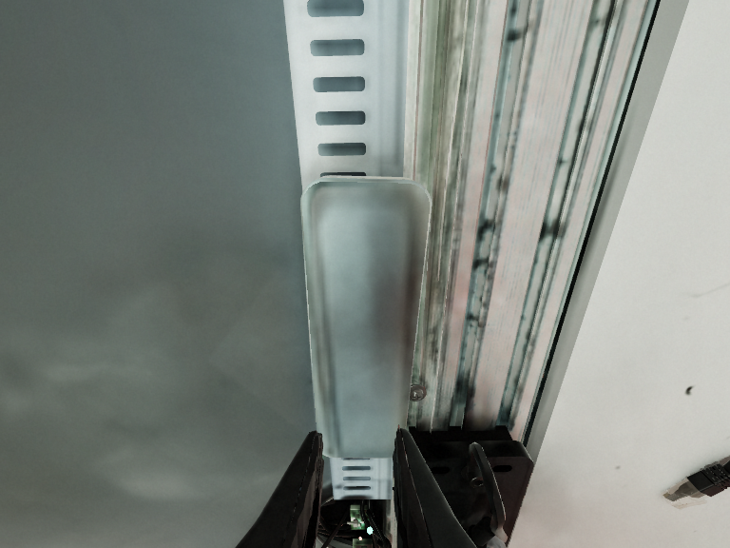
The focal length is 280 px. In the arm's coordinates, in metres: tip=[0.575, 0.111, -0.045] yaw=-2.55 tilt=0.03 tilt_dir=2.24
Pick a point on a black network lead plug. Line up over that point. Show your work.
Black network lead plug: pixel (694, 487)
Where the gripper would land: (358, 363)
Offset right in the picture ≈ 0.227 m
Offset up in the picture ≈ -0.112 m
Picture right, in the arm's axes = (cos(yaw), sin(yaw)) = (cos(-2.55), sin(-2.55)) = (-0.830, -0.558)
Picture up, in the arm's axes = (-sin(yaw), cos(yaw)) = (0.558, -0.830)
Move = offset right × picture right + offset up × picture up = 0.227 × (-0.830, -0.558) + (-0.112) × (0.558, -0.830) = (-0.251, -0.034) m
New position = tip + move = (0.575, 0.111) + (-0.251, -0.034) = (0.324, 0.077) m
Length of the move = √((-0.251)² + (-0.034)²) = 0.253 m
Lined up to begin with (within 0.02 m)? 0.253 ≥ 0.02, so no
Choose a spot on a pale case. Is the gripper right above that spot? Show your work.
Pale case: pixel (352, 336)
Where the gripper would land: (358, 363)
Offset right in the picture ≈ -0.002 m
Offset up in the picture ≈ 0.015 m
Picture right, in the arm's axes = (cos(yaw), sin(yaw)) = (cos(-2.55), sin(-2.55)) = (-0.830, -0.558)
Picture up, in the arm's axes = (-sin(yaw), cos(yaw)) = (0.558, -0.830)
Move = offset right × picture right + offset up × picture up = -0.002 × (-0.830, -0.558) + 0.015 × (0.558, -0.830) = (0.010, -0.011) m
New position = tip + move = (0.575, 0.111) + (0.010, -0.011) = (0.585, 0.100) m
Length of the move = √(0.010² + (-0.011)²) = 0.015 m
Lined up (within 0.02 m)? 0.015 < 0.02, so yes
